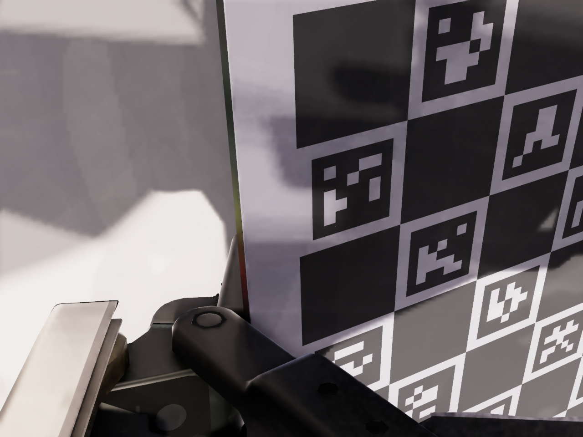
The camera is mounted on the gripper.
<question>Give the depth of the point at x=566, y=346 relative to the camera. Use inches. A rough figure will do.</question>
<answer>It's roughly 7 inches from the lens.</answer>
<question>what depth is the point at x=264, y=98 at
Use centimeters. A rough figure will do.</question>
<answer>Somewhere near 9 centimeters.</answer>
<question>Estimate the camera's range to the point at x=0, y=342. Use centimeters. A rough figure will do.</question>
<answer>18 centimeters.</answer>
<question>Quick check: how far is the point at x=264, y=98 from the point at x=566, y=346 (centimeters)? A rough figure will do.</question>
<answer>Roughly 11 centimeters.</answer>
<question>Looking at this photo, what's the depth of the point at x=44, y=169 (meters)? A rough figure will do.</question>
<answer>0.16 meters or so.</answer>
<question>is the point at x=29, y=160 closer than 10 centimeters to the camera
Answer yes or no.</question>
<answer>No.</answer>
